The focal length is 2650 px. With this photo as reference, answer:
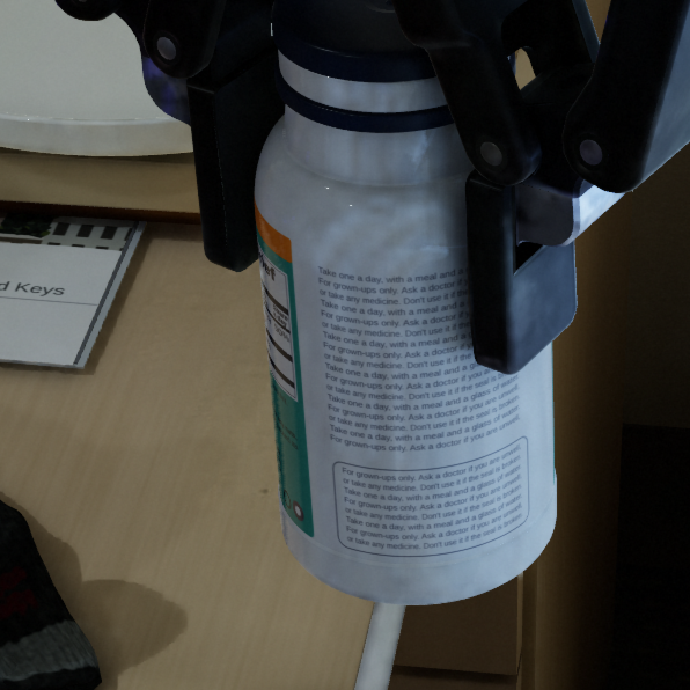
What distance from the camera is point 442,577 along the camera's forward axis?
1.521 feet

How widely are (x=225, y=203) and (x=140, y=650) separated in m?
0.304

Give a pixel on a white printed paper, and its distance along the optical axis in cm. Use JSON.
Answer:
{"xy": [21, 259], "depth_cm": 89.6}

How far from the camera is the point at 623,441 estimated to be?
5.934 feet

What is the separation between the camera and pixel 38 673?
0.714 metres

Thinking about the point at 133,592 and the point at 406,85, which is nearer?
the point at 406,85

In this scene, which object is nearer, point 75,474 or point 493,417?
point 493,417

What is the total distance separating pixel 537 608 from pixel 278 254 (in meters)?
0.554

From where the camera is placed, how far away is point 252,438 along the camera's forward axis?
81.7 centimetres

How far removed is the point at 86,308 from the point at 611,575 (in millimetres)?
774

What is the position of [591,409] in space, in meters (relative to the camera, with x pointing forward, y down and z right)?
(1.231, 0.030, 0.114)

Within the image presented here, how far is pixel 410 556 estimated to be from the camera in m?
0.461

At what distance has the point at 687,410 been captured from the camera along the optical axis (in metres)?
1.791

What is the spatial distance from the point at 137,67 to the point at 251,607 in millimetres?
253

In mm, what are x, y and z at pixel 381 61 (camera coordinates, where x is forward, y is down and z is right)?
(415, -44, 6)

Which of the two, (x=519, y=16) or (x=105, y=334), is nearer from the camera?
(x=519, y=16)

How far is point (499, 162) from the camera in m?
0.404

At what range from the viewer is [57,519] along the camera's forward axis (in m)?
0.785
